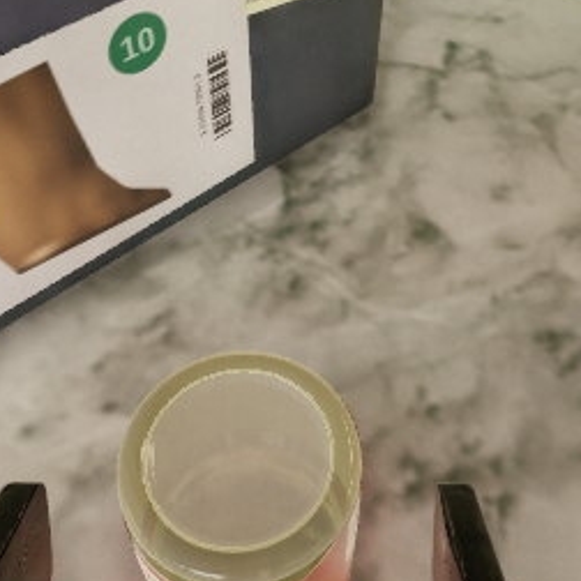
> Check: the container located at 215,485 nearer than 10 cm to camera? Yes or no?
No
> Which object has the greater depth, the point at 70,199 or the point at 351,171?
The point at 351,171
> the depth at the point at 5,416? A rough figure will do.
22 cm
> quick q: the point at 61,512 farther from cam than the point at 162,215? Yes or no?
No
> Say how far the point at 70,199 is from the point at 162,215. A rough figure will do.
4 cm
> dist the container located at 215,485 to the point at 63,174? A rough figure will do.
9 cm
